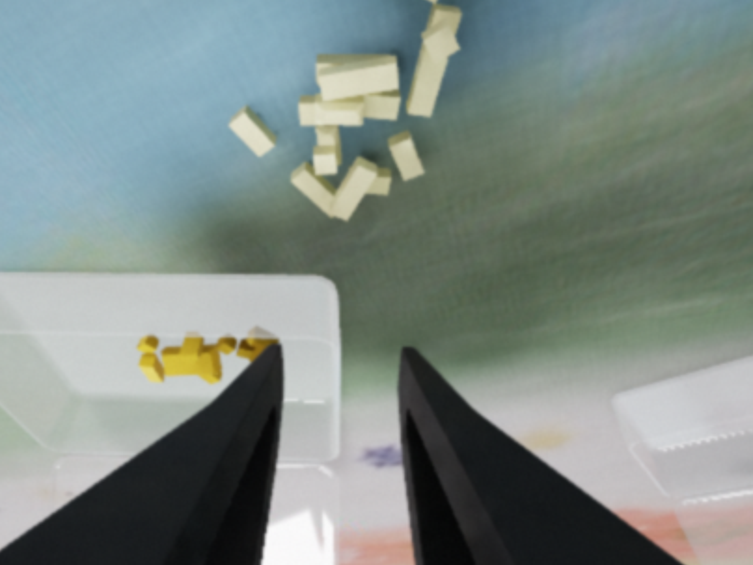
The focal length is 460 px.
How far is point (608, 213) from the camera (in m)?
0.10
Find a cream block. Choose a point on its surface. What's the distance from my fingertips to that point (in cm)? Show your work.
Where the fingertips would meet: pixel (341, 365), depth: about 11.5 cm
Cream block: pixel (384, 71), depth: about 7.0 cm
Ahead = object depth - fingertip depth = 7.0 - 11.5 = -4.5 cm
Right of the fingertips: about 0.4 cm
Down from the fingertips: about -5.4 cm
Straight-line distance = sqrt(ahead^2 + right^2 + down^2) = sqrt((-4.5)^2 + 0.4^2 + (-5.4)^2) = 7.0 cm
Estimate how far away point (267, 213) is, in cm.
10.1
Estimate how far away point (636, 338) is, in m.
0.13
